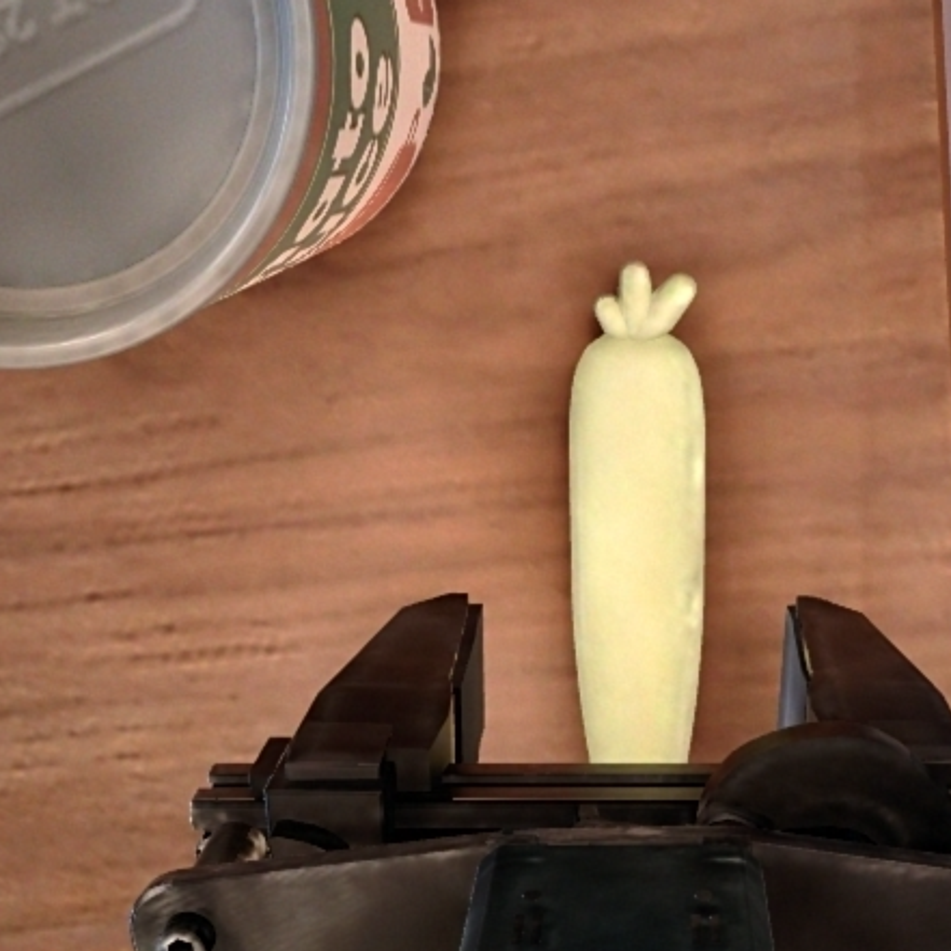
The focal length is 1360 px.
**Question:** Along the gripper's pointing direction, would the yellow green toy vegetable lie beyond a 3 cm advance?
[1] Yes
[2] No
**Answer:** [2]

**Question:** Advance the TCP 1 cm along its approach direction: would it remain short of the spot at pixel (568, 570)?
[1] No
[2] Yes
**Answer:** [2]

**Question:** Which ways, and how much each, should the gripper shift so its fingertips land on the spot at pixel (494, 589)?
[1] left 2.4 cm, up 0.1 cm and forward 3.2 cm
[2] right 2.4 cm, up 0.1 cm and forward 3.2 cm
**Answer:** [1]

**Question:** How much should the hand move up or down, in its own frame, to line up with the yellow green toy vegetable (centimetres)?
**Answer:** up 0.4 cm

**Question:** Side offset from my fingertips to the yellow green toy vegetable (centimetres)?
**Answer:** right 0.1 cm

**Question:** In the wrist cam view, is the spot at pixel (568, 570) up or down from where the gripper points, and by how much (centimetres)?
**Answer:** up 0.4 cm

**Question:** How far is the spot at pixel (568, 570) laterally from where the fingertips are (centimetres)?
**Answer:** left 1.1 cm

